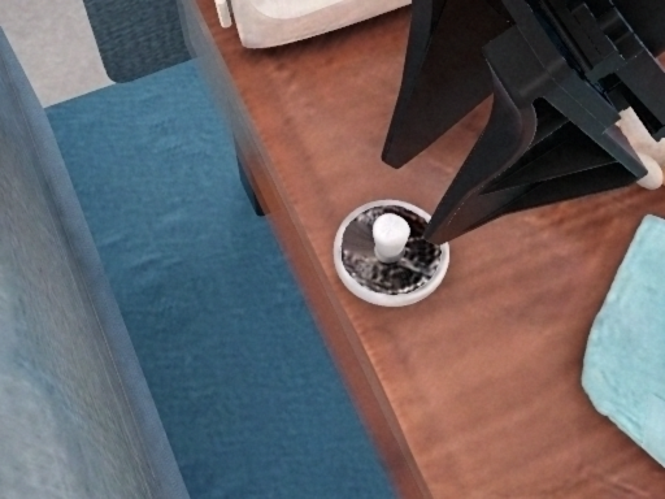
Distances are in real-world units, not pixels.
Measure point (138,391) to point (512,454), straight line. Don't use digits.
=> ten inches
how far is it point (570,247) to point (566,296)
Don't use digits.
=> one inch
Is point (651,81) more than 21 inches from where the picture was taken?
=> no
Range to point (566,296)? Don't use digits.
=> seventeen inches
